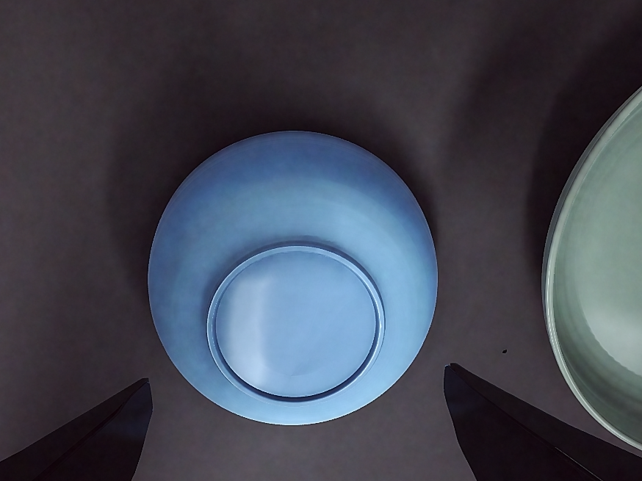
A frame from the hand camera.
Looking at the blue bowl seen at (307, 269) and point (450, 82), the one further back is point (450, 82).
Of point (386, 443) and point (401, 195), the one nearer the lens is point (401, 195).
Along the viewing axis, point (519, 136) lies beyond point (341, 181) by 4.1 cm.
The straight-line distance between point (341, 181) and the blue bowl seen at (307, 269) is 3.5 cm.
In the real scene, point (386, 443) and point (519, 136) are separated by 17.6 cm, point to point.
